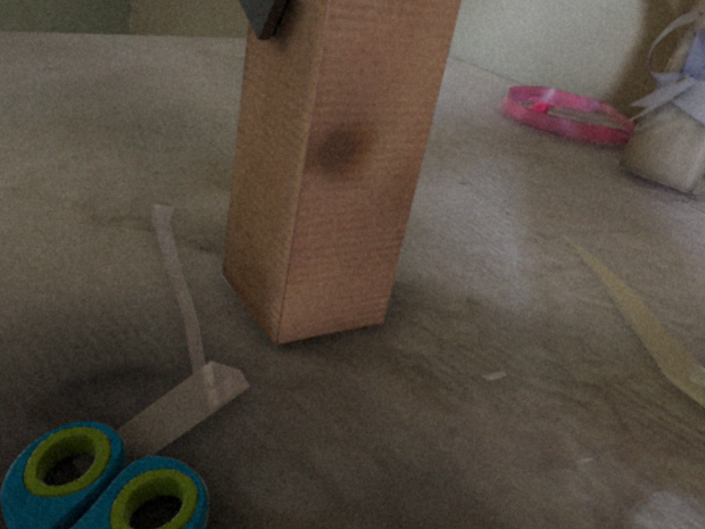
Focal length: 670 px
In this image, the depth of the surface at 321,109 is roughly 0.228m.
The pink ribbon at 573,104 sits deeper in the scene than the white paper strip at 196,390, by 0.481m.
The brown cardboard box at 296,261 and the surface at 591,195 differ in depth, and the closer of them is the brown cardboard box at 296,261.
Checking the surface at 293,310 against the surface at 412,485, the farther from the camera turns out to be the surface at 293,310.
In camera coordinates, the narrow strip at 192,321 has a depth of 0.277m.
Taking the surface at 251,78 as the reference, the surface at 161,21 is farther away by 1.315m.
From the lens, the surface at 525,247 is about 0.409m away.
